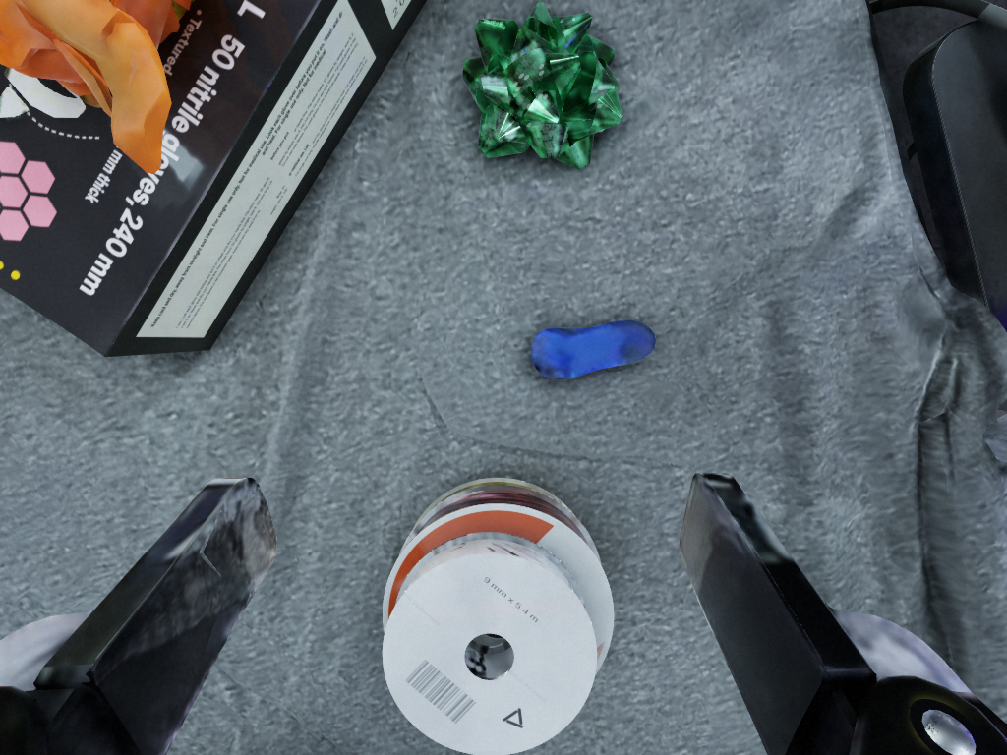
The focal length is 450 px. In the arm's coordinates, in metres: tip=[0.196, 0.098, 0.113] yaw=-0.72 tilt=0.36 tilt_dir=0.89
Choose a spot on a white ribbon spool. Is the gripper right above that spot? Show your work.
White ribbon spool: at (480, 692)
Going straight down, the gripper lands at: (497, 398)
Error right in the picture ≈ -0.006 m
Error up in the picture ≈ -0.106 m
Picture right, in the arm's axes = (cos(yaw), sin(yaw)) = (cos(-0.72), sin(-0.72)) = (0.752, -0.659)
Picture up, in the arm's axes = (-sin(yaw), cos(yaw)) = (0.659, 0.752)
Move = error right · picture right + error up · picture up = -0.006 · (0.752, -0.659) + (-0.106) · (0.659, 0.752) = (-0.074, -0.076) m
Goal = tip + move = (0.196, 0.098) + (-0.074, -0.076) = (0.122, 0.022) m
Distance to move = √((-0.074)² + (-0.076)²) = 0.106 m
Lined up (within 0.02 m)? 0.106 ≥ 0.02, so no
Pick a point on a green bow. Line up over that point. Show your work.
Green bow: at (536, 97)
Going straight down, the gripper lands at: (497, 398)
Error right in the picture ≈ 0.018 m
Error up in the picture ≈ 0.131 m
Picture right, in the arm's axes = (cos(yaw), sin(yaw)) = (cos(-0.72), sin(-0.72)) = (0.752, -0.659)
Picture up, in the arm's axes = (-sin(yaw), cos(yaw)) = (0.659, 0.752)
Move = error right · picture right + error up · picture up = 0.018 · (0.752, -0.659) + 0.131 · (0.659, 0.752) = (0.100, 0.087) m
Goal = tip + move = (0.196, 0.098) + (0.100, 0.087) = (0.296, 0.185) m
Distance to move = √(0.100² + 0.087²) = 0.133 m
Lined up before moving (within 0.02 m)? 0.133 ≥ 0.02, so no
